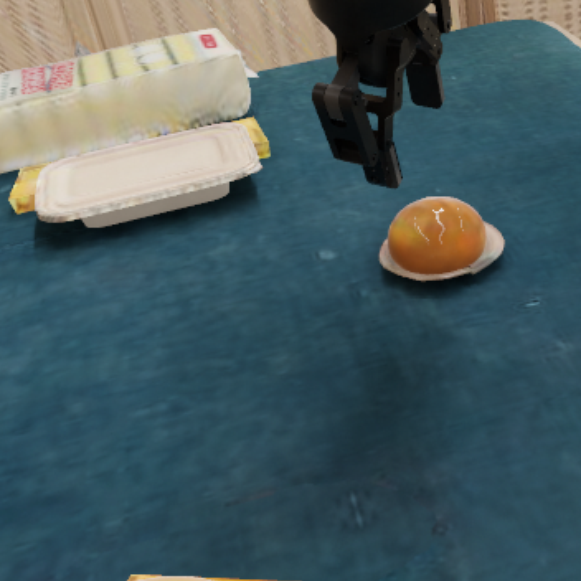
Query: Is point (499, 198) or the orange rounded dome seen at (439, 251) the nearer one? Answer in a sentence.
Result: The nearer to the camera, of point (499, 198) and the orange rounded dome seen at (439, 251), is the orange rounded dome seen at (439, 251).
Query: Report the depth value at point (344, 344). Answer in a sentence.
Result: Looking through the camera, point (344, 344) is about 639 mm away.
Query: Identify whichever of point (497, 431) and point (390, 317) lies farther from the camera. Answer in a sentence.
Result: Of point (497, 431) and point (390, 317), the one farther from the camera is point (390, 317).
